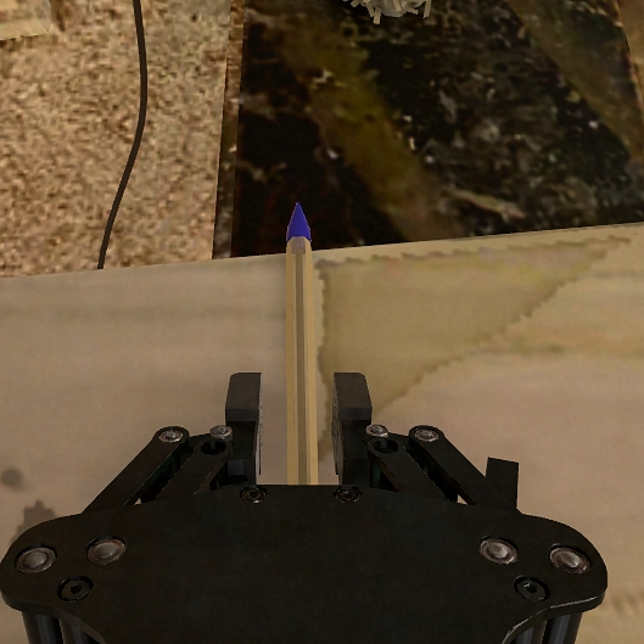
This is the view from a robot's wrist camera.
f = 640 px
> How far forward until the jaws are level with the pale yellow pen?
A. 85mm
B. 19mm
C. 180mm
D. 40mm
B
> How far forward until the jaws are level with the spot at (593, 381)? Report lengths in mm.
17mm
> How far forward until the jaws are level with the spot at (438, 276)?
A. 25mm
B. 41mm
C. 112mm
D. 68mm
B
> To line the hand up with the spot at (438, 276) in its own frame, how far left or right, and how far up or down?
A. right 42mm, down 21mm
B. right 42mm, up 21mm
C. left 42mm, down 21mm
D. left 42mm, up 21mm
B
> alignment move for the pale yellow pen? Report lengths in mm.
Right 2mm, up 9mm
